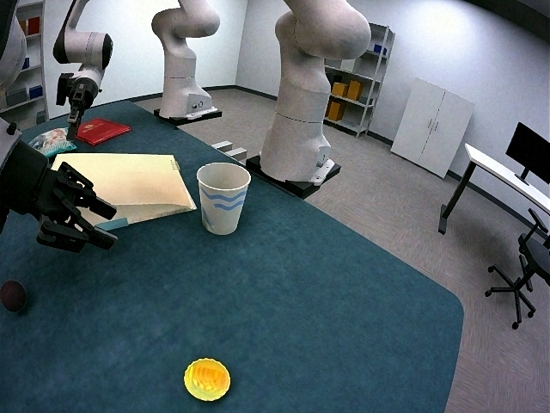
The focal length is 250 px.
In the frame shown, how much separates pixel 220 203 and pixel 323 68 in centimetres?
37.9

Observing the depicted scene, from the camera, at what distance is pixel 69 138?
43.1 cm

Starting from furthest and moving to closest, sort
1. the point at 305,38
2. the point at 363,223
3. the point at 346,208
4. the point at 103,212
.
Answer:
the point at 346,208 > the point at 363,223 > the point at 305,38 > the point at 103,212

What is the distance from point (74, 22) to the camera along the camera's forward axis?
1.233ft

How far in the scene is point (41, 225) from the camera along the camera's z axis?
0.554ft

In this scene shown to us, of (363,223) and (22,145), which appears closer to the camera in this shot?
(22,145)

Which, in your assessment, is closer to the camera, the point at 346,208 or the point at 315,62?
the point at 315,62

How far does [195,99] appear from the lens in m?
0.78

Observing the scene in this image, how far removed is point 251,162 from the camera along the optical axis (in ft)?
1.95

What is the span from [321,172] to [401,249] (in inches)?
53.30

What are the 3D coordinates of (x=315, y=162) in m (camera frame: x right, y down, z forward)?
(0.090, -0.098, 0.539)

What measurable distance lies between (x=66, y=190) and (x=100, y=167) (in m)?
0.25

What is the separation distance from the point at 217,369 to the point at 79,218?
22.9 centimetres

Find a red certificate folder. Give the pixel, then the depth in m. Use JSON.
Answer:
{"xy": [94, 131], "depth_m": 0.655}

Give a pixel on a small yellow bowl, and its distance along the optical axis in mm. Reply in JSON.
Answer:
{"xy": [204, 386], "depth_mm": 211}

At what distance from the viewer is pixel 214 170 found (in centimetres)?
40.5

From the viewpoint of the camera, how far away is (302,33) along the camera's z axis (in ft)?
1.25

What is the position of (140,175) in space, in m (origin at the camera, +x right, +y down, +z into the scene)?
(-0.280, -0.065, 0.463)

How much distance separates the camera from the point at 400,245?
165.5cm

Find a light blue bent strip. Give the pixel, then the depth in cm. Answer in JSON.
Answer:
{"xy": [111, 225], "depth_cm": 36.2}
